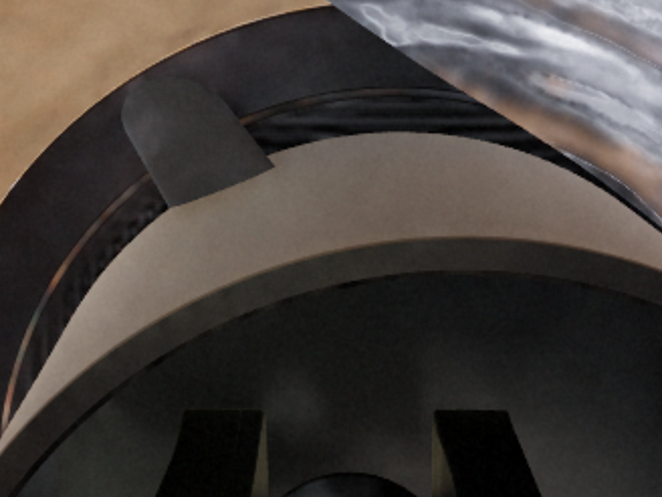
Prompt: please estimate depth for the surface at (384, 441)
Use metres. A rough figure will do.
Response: Approx. 0.18m.

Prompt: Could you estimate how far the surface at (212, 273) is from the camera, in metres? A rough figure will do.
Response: Approx. 0.11m.

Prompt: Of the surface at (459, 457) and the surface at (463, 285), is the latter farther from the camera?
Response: Yep.

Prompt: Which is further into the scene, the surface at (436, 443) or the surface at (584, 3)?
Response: The surface at (584, 3).

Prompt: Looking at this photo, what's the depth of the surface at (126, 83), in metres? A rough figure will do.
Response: Approx. 0.17m.

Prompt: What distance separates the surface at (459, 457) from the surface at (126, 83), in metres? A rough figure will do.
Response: Approx. 0.06m.

